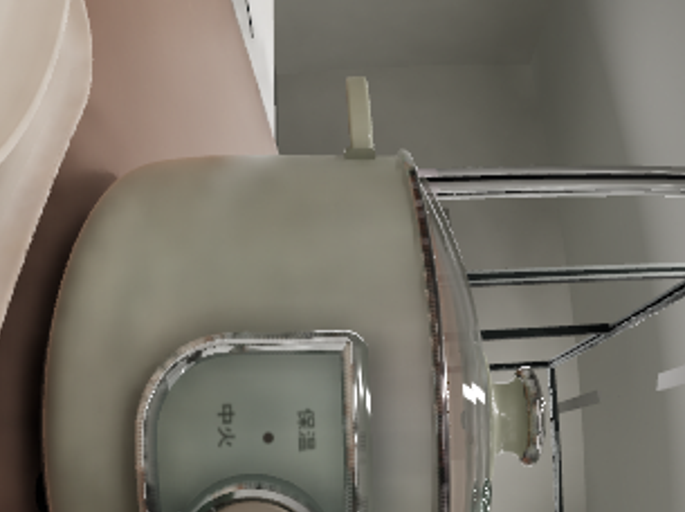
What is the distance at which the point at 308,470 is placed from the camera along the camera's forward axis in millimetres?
158

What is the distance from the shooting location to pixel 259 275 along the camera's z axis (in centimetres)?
18.4

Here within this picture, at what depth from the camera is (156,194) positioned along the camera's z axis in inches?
8.35

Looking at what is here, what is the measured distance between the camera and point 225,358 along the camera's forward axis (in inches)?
6.50

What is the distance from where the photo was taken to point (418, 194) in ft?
0.68

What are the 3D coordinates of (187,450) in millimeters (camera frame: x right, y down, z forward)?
(-41, 51, 157)

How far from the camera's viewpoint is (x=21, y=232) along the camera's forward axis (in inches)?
6.96

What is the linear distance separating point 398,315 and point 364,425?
0.03 metres

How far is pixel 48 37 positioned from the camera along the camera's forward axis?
0.543 ft

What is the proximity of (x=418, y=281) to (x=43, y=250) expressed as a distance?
0.449 ft

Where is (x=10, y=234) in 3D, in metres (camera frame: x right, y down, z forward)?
(-0.101, -0.008, 0.174)

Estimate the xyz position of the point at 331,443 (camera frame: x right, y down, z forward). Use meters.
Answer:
(-0.003, 0.049, 0.159)

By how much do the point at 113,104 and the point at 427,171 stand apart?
0.77m

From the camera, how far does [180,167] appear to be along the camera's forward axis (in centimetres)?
23.4

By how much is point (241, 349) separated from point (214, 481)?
0.04 meters

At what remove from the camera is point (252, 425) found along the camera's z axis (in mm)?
159
